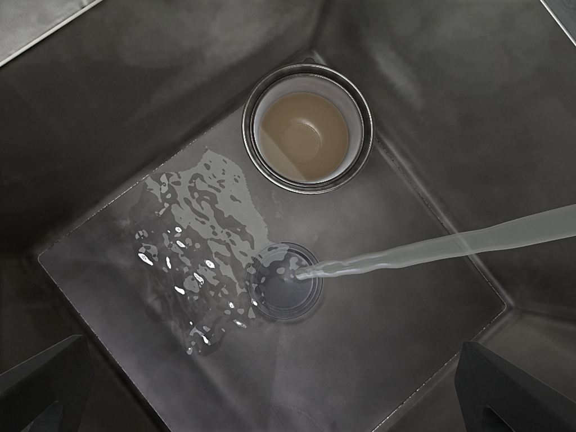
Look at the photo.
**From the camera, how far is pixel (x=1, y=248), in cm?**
Around 49.1 centimeters.

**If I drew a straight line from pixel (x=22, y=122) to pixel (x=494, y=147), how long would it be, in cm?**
Around 43.6 centimeters.

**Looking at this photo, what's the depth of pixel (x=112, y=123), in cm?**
Around 41.7 centimeters.

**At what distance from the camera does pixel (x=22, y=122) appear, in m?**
Around 0.318 meters.

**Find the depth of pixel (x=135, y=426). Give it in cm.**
Around 51.5 centimeters.

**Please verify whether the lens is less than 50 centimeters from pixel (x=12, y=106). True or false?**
True.

